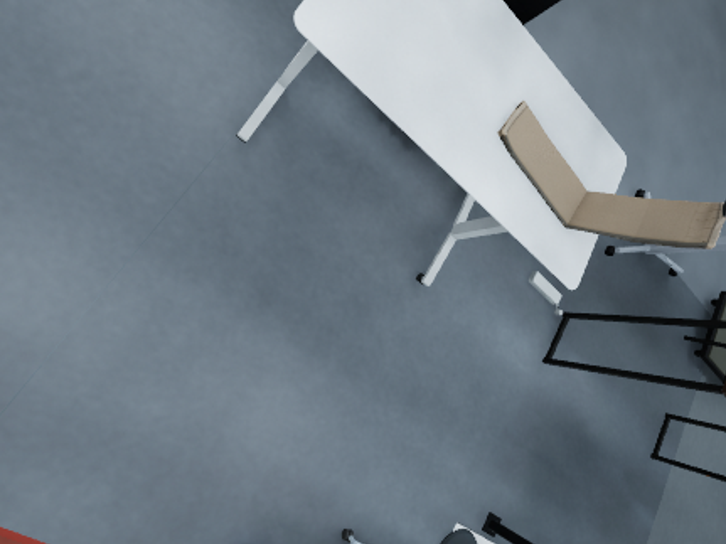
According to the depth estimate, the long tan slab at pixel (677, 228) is 1.3 metres from the camera.
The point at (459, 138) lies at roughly 1.3 metres from the camera.
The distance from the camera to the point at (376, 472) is 2.1 metres.
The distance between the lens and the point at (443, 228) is 2.3 metres.
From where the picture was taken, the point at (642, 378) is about 2.1 metres away.
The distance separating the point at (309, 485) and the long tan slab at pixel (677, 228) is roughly 1.6 metres.
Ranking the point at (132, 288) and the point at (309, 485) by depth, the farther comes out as the point at (309, 485).
